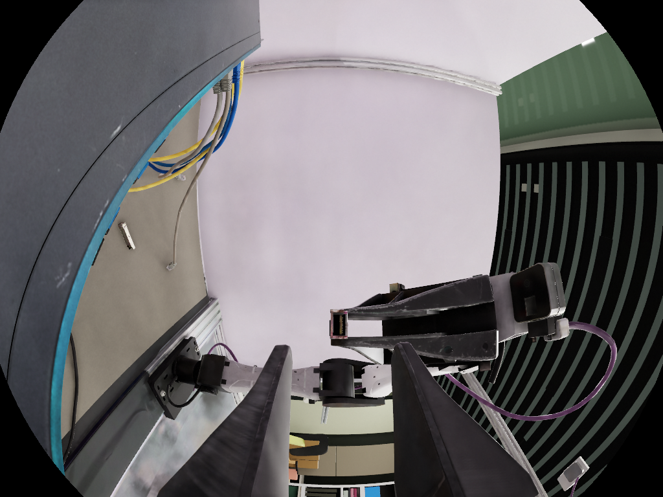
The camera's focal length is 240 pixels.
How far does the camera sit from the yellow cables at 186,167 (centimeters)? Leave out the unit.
28.8
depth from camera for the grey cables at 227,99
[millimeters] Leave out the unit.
197
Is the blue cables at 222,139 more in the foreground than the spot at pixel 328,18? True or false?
true
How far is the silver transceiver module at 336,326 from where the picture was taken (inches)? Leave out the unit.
4.5
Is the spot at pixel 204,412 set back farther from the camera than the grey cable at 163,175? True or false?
true
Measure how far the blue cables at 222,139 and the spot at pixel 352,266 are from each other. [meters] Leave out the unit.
0.531
